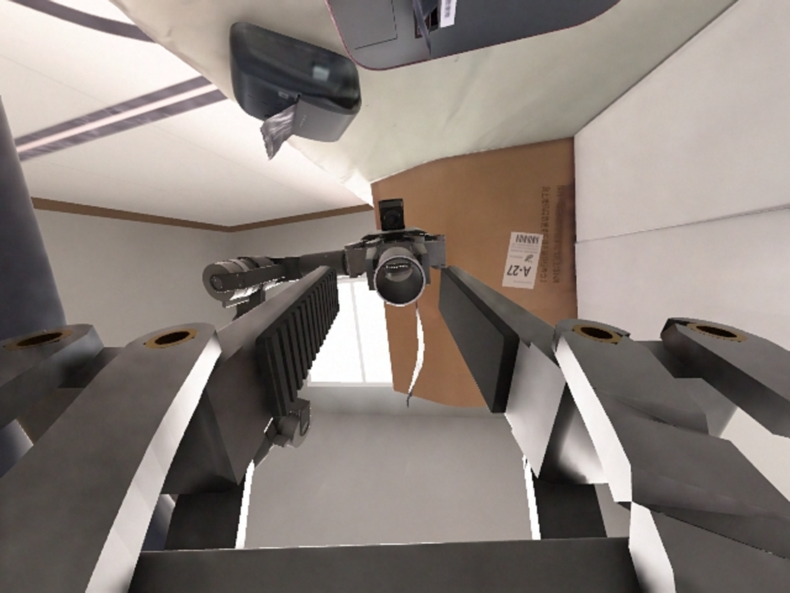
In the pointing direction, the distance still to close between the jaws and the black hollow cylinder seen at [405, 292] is 3.4 cm.
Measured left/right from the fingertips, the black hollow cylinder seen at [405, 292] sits 1.0 cm to the right.
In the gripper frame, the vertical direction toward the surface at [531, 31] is up.
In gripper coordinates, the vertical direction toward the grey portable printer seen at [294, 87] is up.
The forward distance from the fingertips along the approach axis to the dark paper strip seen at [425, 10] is 5.7 cm.
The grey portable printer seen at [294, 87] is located 26.2 cm from the end effector's fingertips.
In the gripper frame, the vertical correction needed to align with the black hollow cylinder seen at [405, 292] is 1.4 cm down.
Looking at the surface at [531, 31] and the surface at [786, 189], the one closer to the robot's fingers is the surface at [531, 31].
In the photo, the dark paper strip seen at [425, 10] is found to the right of the gripper.
